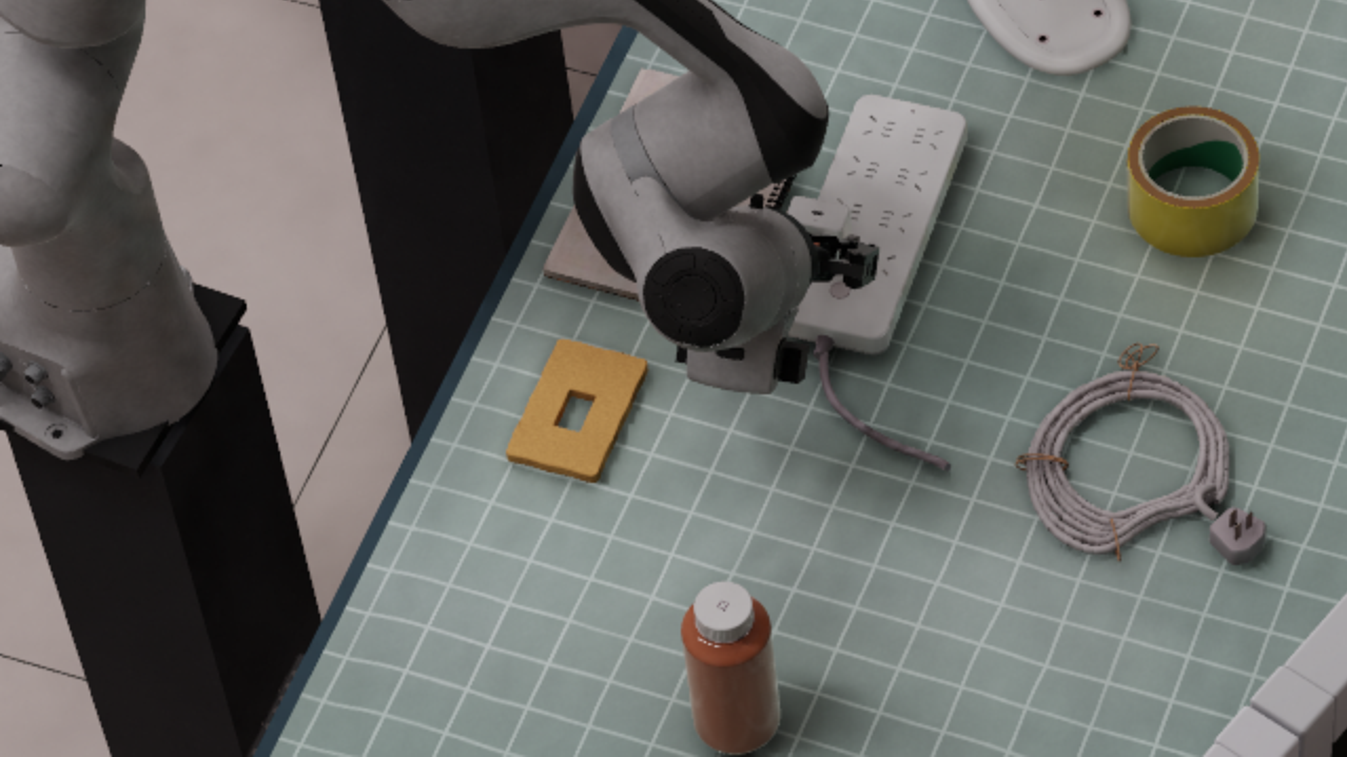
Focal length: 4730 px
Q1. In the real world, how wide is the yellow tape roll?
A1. 0.3 ft

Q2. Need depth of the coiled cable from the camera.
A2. 11.2 ft

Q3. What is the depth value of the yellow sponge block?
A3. 11.6 ft

